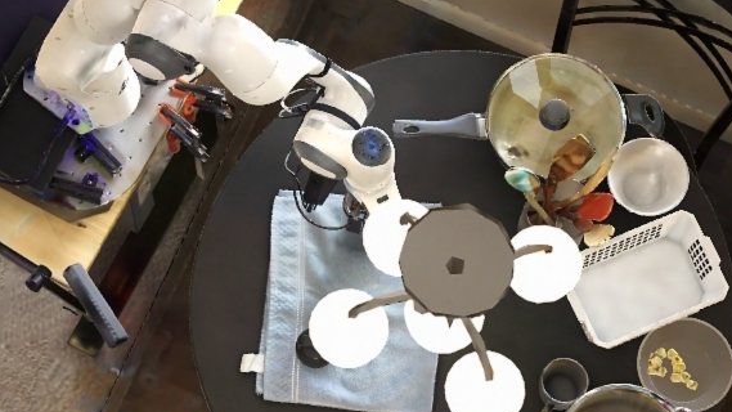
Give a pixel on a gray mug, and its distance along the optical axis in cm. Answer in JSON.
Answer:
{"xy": [565, 390], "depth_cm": 438.3}

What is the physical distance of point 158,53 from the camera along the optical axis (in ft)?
12.190

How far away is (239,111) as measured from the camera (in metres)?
5.322

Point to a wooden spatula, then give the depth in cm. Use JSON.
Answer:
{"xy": [593, 182], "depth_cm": 430.6}

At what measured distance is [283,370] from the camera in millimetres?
4375

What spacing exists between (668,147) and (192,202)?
1280mm

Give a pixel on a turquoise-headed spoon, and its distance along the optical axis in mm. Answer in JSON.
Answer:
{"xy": [516, 174], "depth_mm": 4263}

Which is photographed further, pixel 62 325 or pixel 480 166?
pixel 62 325

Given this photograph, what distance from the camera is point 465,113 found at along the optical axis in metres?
4.544

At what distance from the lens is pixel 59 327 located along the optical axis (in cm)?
516.1

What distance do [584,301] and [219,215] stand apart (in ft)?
2.395

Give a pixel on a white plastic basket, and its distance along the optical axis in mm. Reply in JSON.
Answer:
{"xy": [602, 300], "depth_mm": 4437}

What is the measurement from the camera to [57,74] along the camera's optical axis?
13.084 feet

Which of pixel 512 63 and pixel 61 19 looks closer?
pixel 61 19

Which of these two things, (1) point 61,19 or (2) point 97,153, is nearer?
(1) point 61,19

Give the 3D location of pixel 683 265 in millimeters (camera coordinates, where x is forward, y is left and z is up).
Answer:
(4463, -618, -117)

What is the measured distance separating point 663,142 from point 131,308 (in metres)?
1.377

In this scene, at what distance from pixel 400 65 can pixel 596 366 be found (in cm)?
71.6

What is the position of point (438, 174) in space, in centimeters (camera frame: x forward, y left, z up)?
(450.6, -14.2, 6.2)

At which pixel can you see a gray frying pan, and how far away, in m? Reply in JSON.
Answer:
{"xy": [476, 129], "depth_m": 4.468}

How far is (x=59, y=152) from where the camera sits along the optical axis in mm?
4339

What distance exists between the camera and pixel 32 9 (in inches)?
175.32

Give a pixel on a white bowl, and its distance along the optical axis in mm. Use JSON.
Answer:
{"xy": [659, 182], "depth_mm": 4502}
